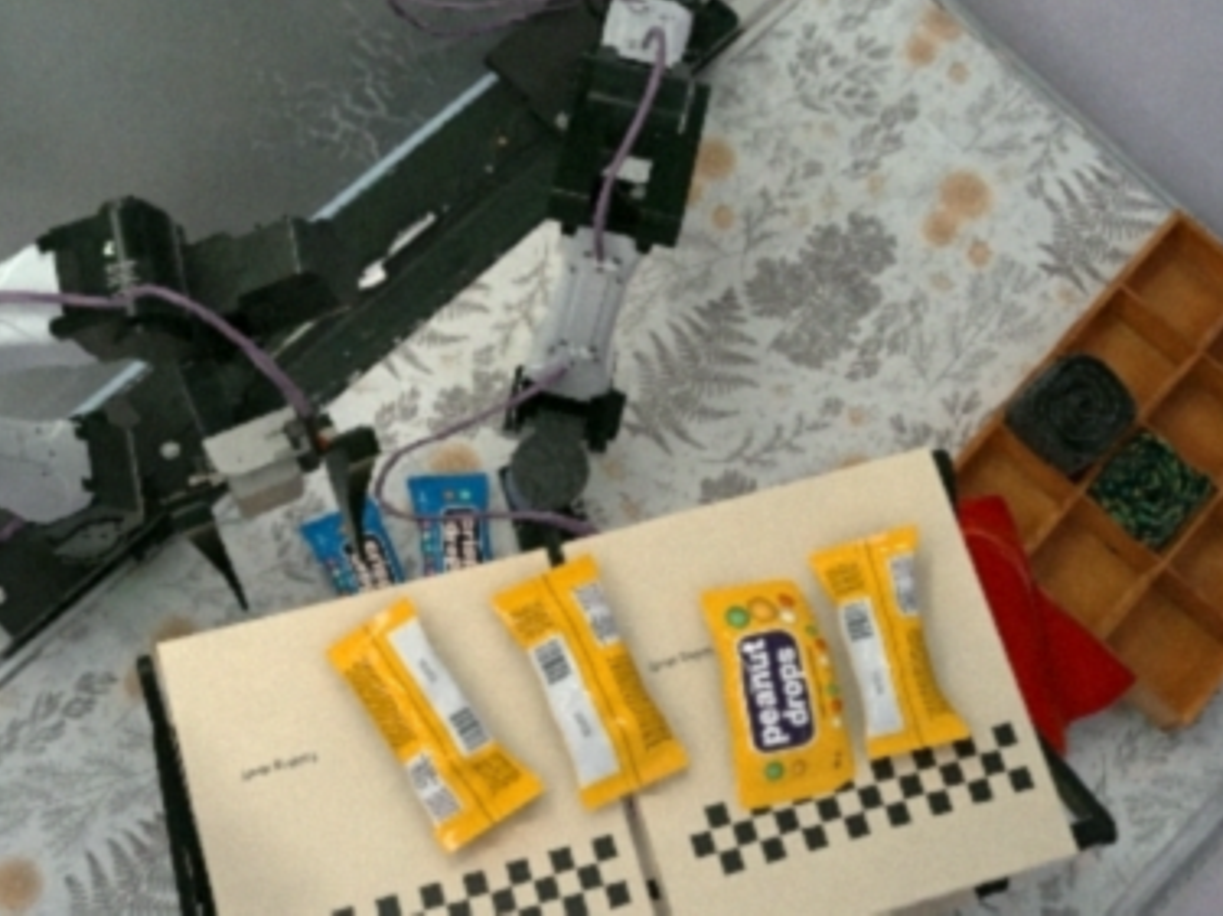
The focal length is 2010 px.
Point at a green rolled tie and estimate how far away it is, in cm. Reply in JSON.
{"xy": [1143, 480], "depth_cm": 161.6}
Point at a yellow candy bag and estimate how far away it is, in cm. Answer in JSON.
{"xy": [803, 754], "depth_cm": 112.1}
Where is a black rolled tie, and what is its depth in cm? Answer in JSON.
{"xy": [1084, 386], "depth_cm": 162.2}
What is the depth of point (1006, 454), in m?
1.661
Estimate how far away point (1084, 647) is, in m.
1.543
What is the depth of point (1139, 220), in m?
1.755
